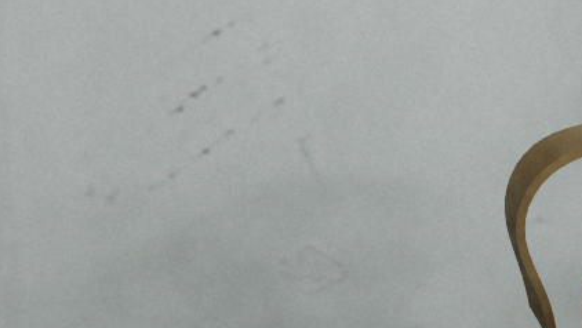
Work out how far the brown band at column 570, row 138 is from the camera's viewpoint.
[1] 85 mm
[2] 151 mm
Answer: 2
How far does the camera sit from pixel column 257, row 141?
[1] 469 mm
[2] 237 mm
Answer: 2
How far is pixel column 520, row 117 from me, looking through this camera?
[1] 230 mm
[2] 502 mm
Answer: 1
How far does the camera sit from pixel column 112, row 113?
[1] 473 mm
[2] 120 mm
[3] 239 mm
[4] 61 mm
Answer: 3
Please tell me the depth of pixel column 348, row 131 as seen from the camera.
[1] 234 mm
[2] 368 mm
[3] 149 mm
[4] 95 mm
Answer: 1
Distance, the brown band at column 570, row 138 to pixel column 112, row 113?
[1] 111 mm
[2] 199 mm
Answer: 1
How far back from the lens is pixel column 446, row 3?
[1] 226 mm
[2] 112 mm
[3] 28 mm
[4] 56 mm
Answer: 1
